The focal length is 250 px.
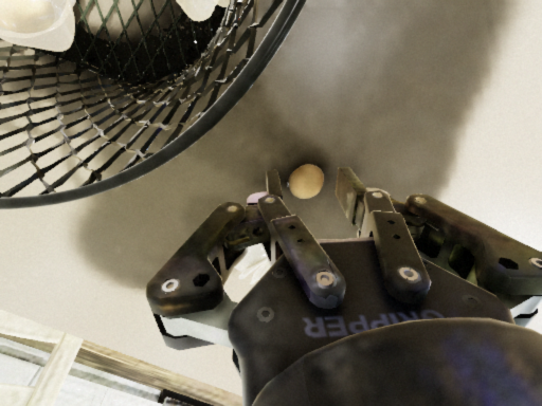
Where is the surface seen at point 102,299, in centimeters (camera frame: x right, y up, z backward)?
(-15.0, -8.6, -22.6)

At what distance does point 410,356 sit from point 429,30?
0.17 metres

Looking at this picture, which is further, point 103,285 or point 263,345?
point 103,285

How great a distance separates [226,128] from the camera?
0.519 ft

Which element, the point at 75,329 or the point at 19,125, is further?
the point at 75,329

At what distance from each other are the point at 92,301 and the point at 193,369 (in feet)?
0.46

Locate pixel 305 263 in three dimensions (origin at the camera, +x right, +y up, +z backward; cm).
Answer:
(1.1, -2.0, -8.2)

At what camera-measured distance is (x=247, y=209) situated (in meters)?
0.13

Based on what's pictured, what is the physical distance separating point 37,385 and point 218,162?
16.03 inches

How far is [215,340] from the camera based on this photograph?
0.266 ft

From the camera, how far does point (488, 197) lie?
0.20 meters

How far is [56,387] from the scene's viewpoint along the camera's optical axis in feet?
1.09

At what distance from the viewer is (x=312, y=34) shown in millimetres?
136

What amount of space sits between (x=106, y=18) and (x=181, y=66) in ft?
0.13

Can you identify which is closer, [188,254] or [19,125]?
[188,254]

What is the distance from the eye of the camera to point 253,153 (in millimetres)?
167

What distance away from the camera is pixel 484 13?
0.446 ft
